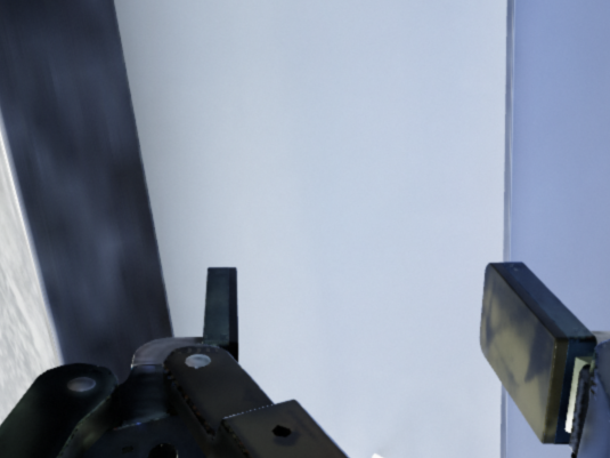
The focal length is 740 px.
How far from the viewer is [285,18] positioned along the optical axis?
0.241 metres

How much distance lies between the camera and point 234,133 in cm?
23.7

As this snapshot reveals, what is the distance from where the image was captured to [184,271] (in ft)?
0.767

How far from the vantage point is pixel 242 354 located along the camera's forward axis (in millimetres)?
256

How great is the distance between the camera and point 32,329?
8.02 inches

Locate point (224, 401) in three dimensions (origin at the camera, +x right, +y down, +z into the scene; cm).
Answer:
(-1.2, 2.5, 10.6)

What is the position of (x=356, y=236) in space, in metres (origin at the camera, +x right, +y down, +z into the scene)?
(0.017, 0.004, 0.280)

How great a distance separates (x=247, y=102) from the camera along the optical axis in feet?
0.780

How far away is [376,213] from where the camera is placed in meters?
0.284

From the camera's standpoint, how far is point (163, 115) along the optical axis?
0.719 ft

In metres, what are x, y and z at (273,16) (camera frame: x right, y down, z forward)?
(-0.011, -0.065, 0.238)

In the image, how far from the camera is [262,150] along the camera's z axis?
0.245m
